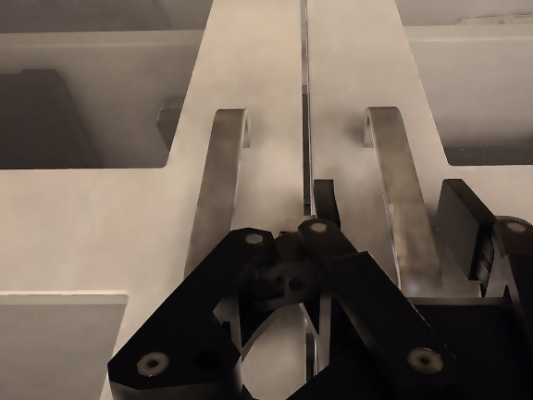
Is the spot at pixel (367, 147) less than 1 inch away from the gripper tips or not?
no
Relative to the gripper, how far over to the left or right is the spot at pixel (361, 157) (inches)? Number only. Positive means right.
-0.2
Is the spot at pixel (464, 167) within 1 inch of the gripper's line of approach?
no
